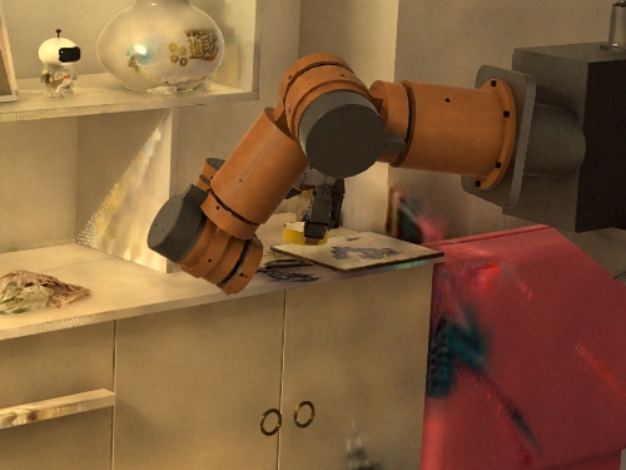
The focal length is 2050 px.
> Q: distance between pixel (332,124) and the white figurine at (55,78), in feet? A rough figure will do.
2 ft
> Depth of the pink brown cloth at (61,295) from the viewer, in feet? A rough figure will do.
11 ft
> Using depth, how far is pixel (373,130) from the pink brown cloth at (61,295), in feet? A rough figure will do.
2 ft
